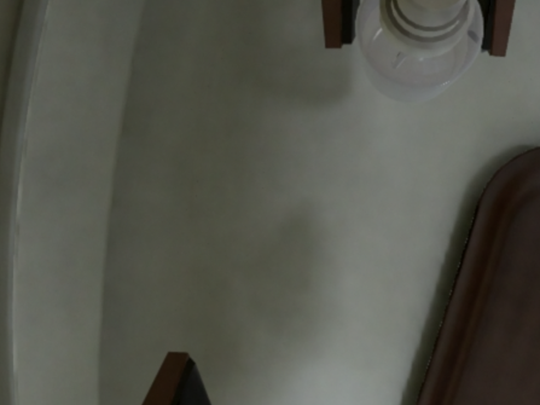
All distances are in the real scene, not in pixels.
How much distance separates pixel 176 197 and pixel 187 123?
0.144ft

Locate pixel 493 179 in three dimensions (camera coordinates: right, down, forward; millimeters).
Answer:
(116, -13, 283)

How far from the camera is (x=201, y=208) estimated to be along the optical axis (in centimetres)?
34.1

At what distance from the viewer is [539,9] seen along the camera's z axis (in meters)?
0.287

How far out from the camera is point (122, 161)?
0.350 m

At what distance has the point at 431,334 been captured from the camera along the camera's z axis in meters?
0.318

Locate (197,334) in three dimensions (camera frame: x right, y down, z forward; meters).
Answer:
(-0.047, 0.080, 0.351)

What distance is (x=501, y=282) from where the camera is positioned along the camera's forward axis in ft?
0.994

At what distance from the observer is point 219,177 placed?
0.337 m

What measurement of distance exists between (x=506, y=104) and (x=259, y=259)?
168mm

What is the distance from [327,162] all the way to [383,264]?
0.066 metres

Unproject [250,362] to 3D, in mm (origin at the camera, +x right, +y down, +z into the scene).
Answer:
(-14, 97, 345)

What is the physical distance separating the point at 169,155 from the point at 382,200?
0.423 feet

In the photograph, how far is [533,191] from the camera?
29.3 centimetres

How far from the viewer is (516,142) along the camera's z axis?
29.7cm

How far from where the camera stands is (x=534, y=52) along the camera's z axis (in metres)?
0.290
